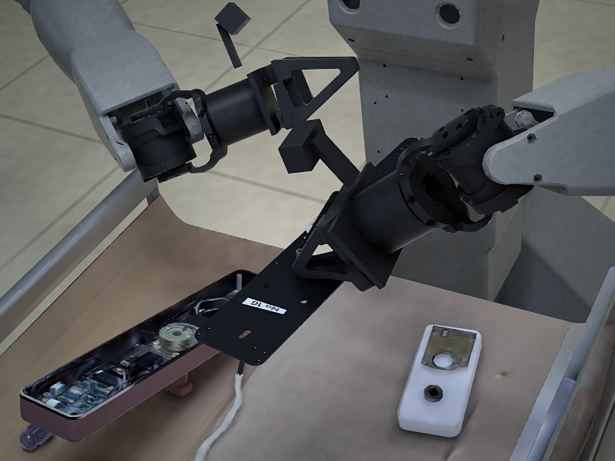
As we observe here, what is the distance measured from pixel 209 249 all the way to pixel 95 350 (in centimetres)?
30.6

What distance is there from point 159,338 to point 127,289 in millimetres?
199

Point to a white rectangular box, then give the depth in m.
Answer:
[440, 420], 1.054 m

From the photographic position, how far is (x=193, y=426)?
3.665 feet

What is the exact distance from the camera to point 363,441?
1074 mm

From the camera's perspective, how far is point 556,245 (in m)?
1.64

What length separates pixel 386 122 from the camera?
1.33 m

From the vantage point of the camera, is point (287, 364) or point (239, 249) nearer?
point (287, 364)

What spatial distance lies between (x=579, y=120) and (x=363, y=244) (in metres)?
0.20

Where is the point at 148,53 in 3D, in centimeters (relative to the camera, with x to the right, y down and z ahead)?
(-17.2, -19.2, 112.2)

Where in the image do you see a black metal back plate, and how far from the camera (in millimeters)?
(249,306), 904 millimeters

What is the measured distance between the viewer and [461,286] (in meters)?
1.45

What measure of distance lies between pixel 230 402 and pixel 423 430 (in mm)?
218

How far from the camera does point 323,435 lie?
3.562ft

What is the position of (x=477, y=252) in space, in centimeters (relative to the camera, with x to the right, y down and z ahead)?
(23.0, 3.0, 139.5)

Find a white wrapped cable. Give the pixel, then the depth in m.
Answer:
(201, 456), 1.075 m

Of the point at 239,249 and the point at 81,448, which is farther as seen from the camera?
the point at 239,249

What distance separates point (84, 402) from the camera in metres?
1.01

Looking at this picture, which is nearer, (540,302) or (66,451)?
(66,451)

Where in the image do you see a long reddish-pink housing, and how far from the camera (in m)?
(105,395), 1.025 m

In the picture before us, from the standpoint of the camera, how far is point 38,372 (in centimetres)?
120.0
